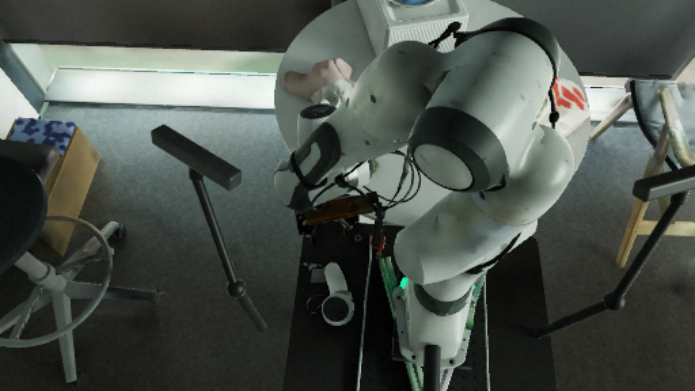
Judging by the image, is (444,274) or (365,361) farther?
(365,361)

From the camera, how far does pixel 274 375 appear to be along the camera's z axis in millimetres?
1846

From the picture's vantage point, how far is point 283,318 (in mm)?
1956

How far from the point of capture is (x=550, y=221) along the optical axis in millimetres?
2193

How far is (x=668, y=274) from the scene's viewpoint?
6.805 ft

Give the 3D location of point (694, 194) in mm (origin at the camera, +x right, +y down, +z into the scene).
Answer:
(1602, -3, 2276)

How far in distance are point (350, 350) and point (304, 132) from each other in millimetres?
515

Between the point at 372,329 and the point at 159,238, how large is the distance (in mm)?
1326

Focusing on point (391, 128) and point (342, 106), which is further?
point (342, 106)

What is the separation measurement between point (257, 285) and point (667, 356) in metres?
1.629

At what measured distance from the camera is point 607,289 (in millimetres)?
2036

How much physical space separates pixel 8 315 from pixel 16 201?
0.682 metres

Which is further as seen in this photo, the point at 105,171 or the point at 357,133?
the point at 105,171

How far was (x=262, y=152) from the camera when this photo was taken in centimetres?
235.9

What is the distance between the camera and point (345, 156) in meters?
0.697

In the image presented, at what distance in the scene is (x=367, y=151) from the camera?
0.683 metres

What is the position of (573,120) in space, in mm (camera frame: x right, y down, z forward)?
(667, -222, 1455)
